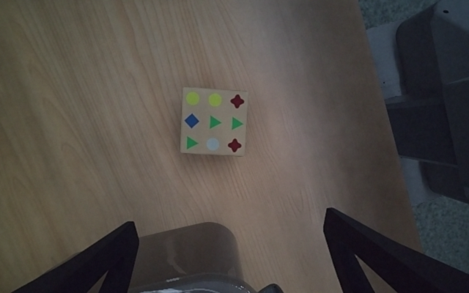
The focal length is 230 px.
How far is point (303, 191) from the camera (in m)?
0.264
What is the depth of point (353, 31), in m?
0.250
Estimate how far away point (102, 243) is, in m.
0.084
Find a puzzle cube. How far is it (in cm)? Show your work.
Location: (212, 132)
Edge pixels: (211, 155), (215, 88)
Size in pixels = √((215 - 211)² + (155 - 88)²) = 67 px
True size ≈ 5.6 cm
Depth = focal length · true size / size in pixels = 230 · 5.6 / 67 = 19.2 cm
